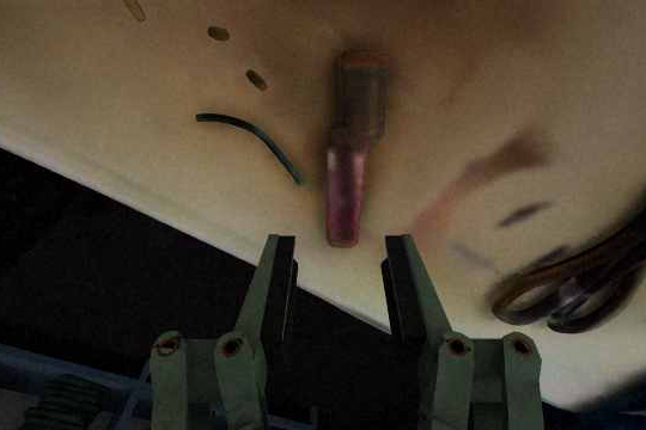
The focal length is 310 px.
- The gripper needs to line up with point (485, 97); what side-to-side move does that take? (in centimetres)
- I'd say 6.0cm to the right.
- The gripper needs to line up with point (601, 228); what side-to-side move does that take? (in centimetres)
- I'd say 14.9cm to the right.
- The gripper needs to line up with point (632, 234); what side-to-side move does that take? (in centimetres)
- I'd say 15.7cm to the right.
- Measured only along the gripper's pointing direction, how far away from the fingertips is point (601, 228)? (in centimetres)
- About 2.7cm along the axis.
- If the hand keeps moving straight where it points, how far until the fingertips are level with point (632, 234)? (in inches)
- Approximately 0.7in.
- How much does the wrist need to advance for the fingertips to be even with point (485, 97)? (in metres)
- Roughly 0.027m ahead of the tips.
